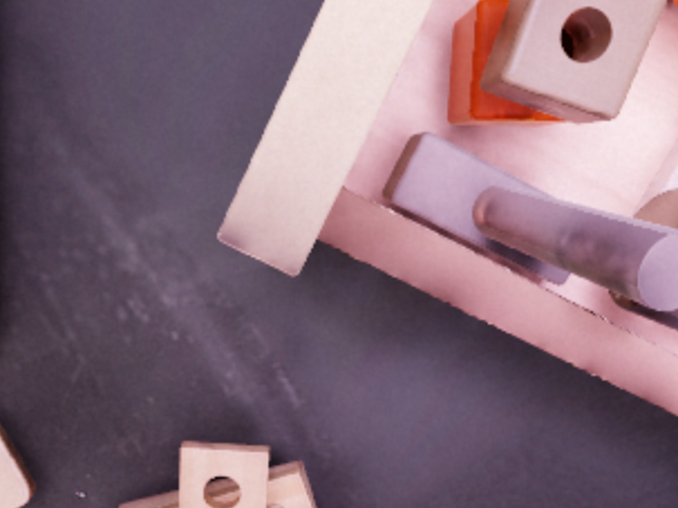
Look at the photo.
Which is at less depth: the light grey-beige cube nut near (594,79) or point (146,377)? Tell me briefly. I'd say the light grey-beige cube nut near (594,79).
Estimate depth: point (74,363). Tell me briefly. Looks like 0.213 m.
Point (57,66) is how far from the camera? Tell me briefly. 0.199 m, roughly.
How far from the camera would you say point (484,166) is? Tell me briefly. Roughly 0.177 m.
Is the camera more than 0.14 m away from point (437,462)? Yes
